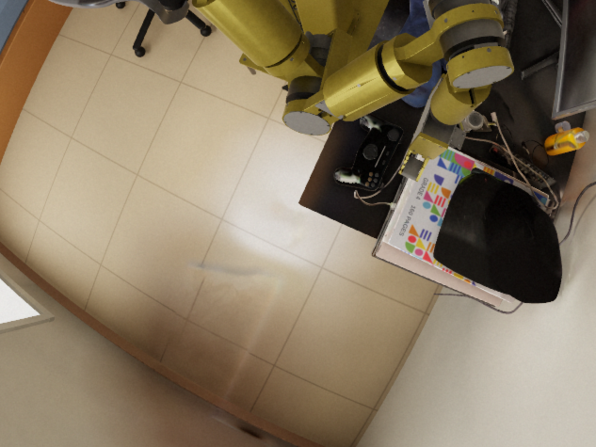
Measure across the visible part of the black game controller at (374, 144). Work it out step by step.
Real span: about 15.1 cm
Opposite edges: (355, 187), (386, 120)
Span in pixels = sqrt((386 - 355)^2 + (187 - 120)^2) = 74 px
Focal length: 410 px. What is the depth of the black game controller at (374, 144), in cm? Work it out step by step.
Distance from the camera = focal length * real span / span in pixels = 410 * 15.1 / 74 = 83.7 cm
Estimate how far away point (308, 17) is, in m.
1.250
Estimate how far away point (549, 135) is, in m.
0.812
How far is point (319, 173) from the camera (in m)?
0.873
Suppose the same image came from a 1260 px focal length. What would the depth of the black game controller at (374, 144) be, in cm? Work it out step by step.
Distance from the camera = focal length * real span / span in pixels = 1260 * 15.1 / 74 = 257.1 cm
